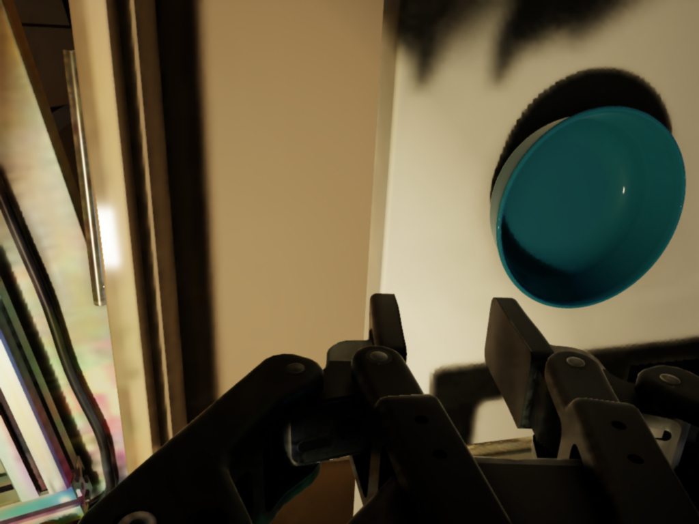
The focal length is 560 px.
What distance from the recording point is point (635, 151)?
0.334m

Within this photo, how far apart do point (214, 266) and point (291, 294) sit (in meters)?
0.083

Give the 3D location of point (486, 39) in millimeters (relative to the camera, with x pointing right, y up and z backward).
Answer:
(74, 120, -306)

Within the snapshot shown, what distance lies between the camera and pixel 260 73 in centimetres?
49.9

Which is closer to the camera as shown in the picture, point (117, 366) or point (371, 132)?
point (117, 366)

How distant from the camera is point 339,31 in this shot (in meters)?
0.502

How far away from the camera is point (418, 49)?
29.9 centimetres

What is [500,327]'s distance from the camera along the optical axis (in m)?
0.161

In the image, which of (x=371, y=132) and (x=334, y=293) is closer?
(x=371, y=132)

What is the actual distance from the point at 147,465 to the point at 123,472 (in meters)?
0.509

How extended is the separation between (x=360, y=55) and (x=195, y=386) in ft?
1.227

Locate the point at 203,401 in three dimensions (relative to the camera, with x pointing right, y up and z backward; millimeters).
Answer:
(-158, -150, -608)

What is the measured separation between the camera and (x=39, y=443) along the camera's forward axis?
45.6 cm

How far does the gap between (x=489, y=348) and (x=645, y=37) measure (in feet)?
0.835

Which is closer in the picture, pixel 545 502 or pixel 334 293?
pixel 545 502

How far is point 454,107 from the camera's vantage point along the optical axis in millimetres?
316

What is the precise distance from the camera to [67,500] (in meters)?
0.486
